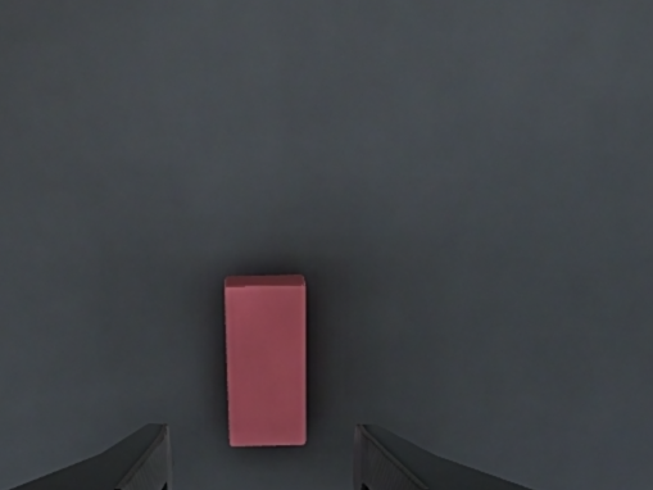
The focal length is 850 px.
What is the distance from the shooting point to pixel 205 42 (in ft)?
0.616

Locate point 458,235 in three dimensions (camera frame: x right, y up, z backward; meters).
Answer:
(0.031, 0.002, -0.207)

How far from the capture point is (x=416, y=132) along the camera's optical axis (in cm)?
19.8

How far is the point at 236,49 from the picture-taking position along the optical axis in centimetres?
18.9

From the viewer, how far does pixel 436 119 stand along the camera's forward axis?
0.650ft

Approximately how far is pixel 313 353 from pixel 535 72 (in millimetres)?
84

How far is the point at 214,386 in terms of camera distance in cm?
21.3

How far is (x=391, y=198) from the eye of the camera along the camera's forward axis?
0.203 metres

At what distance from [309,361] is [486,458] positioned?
55 mm

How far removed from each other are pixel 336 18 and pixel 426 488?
0.354 ft

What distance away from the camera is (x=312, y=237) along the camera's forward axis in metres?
0.204

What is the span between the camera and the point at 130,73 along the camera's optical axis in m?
0.188

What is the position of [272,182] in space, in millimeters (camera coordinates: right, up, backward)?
(-13, 14, -199)
